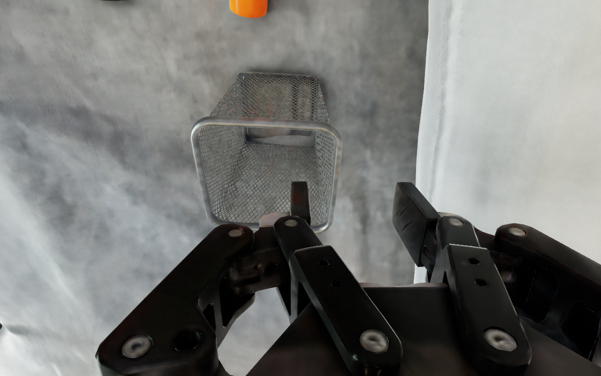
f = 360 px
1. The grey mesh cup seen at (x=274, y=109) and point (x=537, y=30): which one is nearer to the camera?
Point (x=537, y=30) is the nearer one.
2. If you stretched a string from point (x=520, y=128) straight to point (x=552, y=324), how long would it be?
About 8.0 cm apart.
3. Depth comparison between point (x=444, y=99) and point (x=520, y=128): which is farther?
Point (x=444, y=99) is the more distant one.
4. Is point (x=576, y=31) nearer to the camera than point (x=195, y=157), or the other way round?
Should be point (x=576, y=31).
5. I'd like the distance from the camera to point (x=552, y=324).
Its depth is about 10.9 cm.
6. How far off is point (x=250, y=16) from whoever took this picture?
Point (x=250, y=16) sits about 25.9 cm away.
